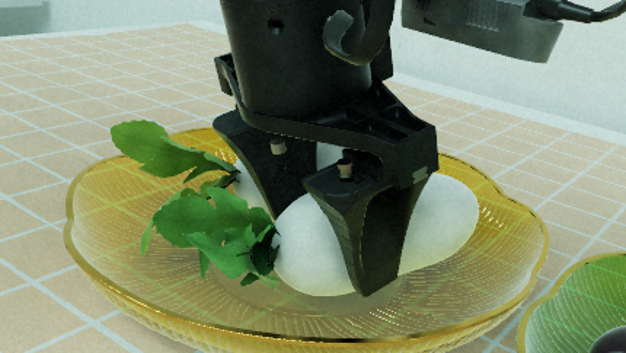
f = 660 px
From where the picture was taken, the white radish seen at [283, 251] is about 0.307 m away.
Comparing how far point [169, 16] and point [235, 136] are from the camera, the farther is point [169, 16].
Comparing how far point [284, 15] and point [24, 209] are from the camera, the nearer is point [284, 15].
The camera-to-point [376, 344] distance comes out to 0.247 m.
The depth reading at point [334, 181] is 0.259 m.
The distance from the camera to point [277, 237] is 0.311 m.
